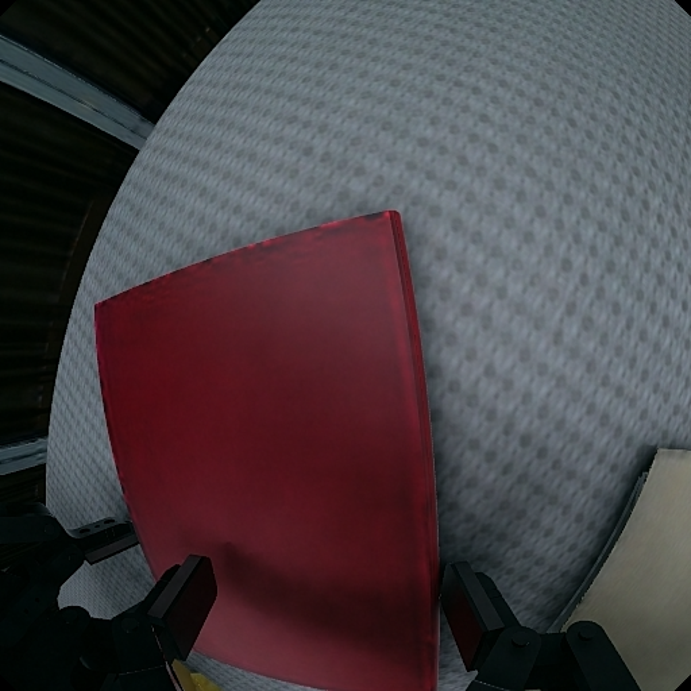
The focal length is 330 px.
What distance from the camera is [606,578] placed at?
0.236 feet

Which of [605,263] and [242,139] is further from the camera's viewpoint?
[242,139]

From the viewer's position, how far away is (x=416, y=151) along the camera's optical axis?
9.9 centimetres

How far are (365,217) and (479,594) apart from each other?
0.393ft

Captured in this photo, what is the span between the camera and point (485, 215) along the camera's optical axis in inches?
3.72

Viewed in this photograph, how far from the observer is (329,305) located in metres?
0.096

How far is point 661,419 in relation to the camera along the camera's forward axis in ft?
0.254

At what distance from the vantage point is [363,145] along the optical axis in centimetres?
10.4

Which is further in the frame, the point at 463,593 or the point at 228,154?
the point at 228,154

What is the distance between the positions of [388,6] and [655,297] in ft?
0.573

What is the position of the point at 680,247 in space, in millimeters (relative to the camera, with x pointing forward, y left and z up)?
(73, -126, 37)

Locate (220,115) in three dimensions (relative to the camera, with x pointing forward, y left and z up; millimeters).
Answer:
(121, 59, 109)

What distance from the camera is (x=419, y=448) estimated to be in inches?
3.53

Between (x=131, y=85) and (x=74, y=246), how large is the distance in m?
0.202

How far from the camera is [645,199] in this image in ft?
0.252

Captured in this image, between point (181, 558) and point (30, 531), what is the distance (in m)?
0.073

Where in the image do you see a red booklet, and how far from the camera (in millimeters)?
(231, 408), 105 millimeters

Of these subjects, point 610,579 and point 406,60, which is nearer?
point 610,579
